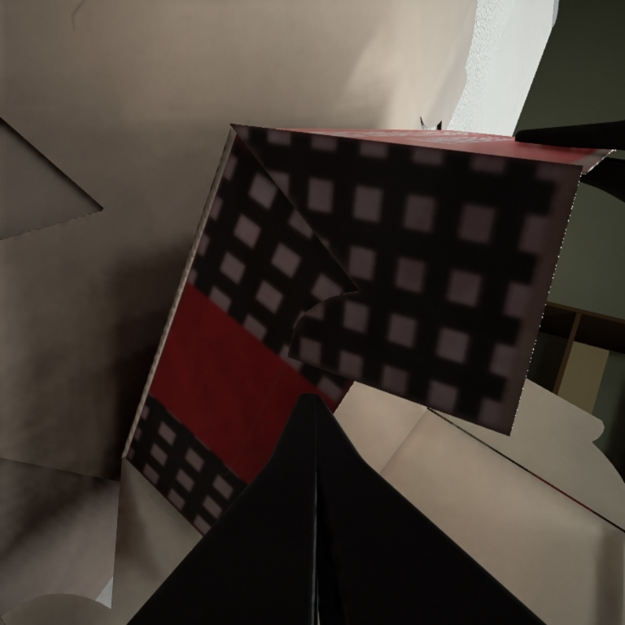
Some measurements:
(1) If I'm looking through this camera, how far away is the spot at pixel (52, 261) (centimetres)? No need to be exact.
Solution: 15 centimeters
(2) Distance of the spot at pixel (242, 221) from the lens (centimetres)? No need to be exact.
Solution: 13 centimeters
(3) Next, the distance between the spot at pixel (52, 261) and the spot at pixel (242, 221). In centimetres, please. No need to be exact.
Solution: 6 centimeters
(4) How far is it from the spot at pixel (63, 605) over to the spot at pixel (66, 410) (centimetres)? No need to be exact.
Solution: 6 centimeters
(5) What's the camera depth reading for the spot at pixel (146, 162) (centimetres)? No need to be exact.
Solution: 17 centimeters
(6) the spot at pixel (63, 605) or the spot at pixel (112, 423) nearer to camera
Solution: The spot at pixel (63, 605)
